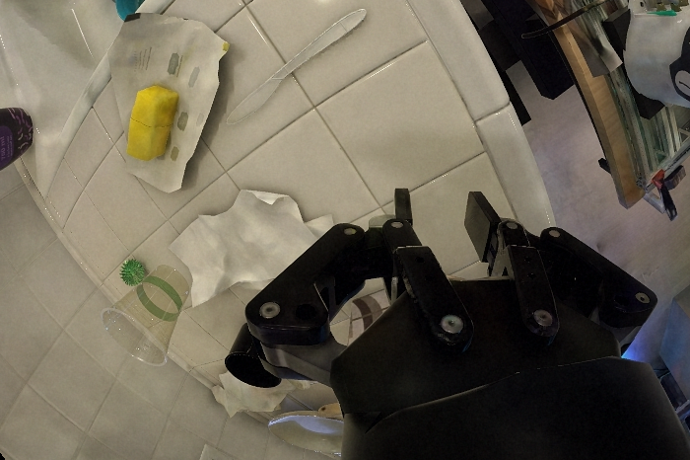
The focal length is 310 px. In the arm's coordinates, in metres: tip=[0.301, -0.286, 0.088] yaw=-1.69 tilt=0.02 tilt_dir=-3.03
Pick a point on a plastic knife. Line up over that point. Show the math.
Plastic knife: at (349, 24)
Where the gripper would land: (416, 146)
Offset right in the image ≈ -0.058 m
Offset up in the image ≈ 0.103 m
Image right, in the arm's axes = (cos(yaw), sin(yaw)) = (cos(-1.69), sin(-1.69)) = (-0.119, -0.993)
Image up, in the arm's axes = (-sin(yaw), cos(yaw)) = (0.993, -0.119)
Move = offset right · image right + offset up · image up = -0.058 · (-0.119, -0.993) + 0.103 · (0.993, -0.119) = (0.109, 0.045) m
New position = tip + move = (0.301, -0.286) + (0.109, 0.045) = (0.410, -0.241) m
Distance to move = √(0.109² + 0.045²) = 0.118 m
Lined up before moving (within 0.02 m)? 0.118 ≥ 0.02, so no
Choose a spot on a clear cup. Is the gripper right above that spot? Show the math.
Clear cup: at (153, 321)
Where the gripper would land: (416, 146)
Offset right in the image ≈ -0.271 m
Offset up in the image ≈ -0.159 m
Image right, in the arm's axes = (cos(yaw), sin(yaw)) = (cos(-1.69), sin(-1.69)) = (-0.119, -0.993)
Image up, in the arm's axes = (-sin(yaw), cos(yaw)) = (0.993, -0.119)
Move = offset right · image right + offset up · image up = -0.271 · (-0.119, -0.993) + (-0.159) · (0.993, -0.119) = (-0.126, 0.288) m
New position = tip + move = (0.301, -0.286) + (-0.126, 0.288) = (0.175, 0.002) m
Distance to move = √((-0.126)² + 0.288²) = 0.314 m
Lined up (within 0.02 m)? 0.314 ≥ 0.02, so no
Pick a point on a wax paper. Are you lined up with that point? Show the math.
Wax paper: at (185, 64)
Where the gripper would land: (416, 146)
Offset right in the image ≈ -0.211 m
Offset up in the image ≈ 0.081 m
Image right, in the arm's axes = (cos(yaw), sin(yaw)) = (cos(-1.69), sin(-1.69)) = (-0.119, -0.993)
Image up, in the arm's axes = (-sin(yaw), cos(yaw)) = (0.993, -0.119)
Move = offset right · image right + offset up · image up = -0.211 · (-0.119, -0.993) + 0.081 · (0.993, -0.119) = (0.106, 0.200) m
New position = tip + move = (0.301, -0.286) + (0.106, 0.200) = (0.407, -0.086) m
Distance to move = √(0.106² + 0.200²) = 0.226 m
Lined up (within 0.02 m)? 0.226 ≥ 0.02, so no
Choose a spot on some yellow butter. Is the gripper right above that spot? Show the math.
Yellow butter: at (155, 107)
Where the gripper would land: (416, 146)
Offset right in the image ≈ -0.231 m
Offset up in the image ≈ 0.049 m
Image right, in the arm's axes = (cos(yaw), sin(yaw)) = (cos(-1.69), sin(-1.69)) = (-0.119, -0.993)
Image up, in the arm's axes = (-sin(yaw), cos(yaw)) = (0.993, -0.119)
Move = offset right · image right + offset up · image up = -0.231 · (-0.119, -0.993) + 0.049 · (0.993, -0.119) = (0.076, 0.224) m
New position = tip + move = (0.301, -0.286) + (0.076, 0.224) = (0.377, -0.062) m
Distance to move = √(0.076² + 0.224²) = 0.237 m
Lined up (within 0.02 m)? 0.237 ≥ 0.02, so no
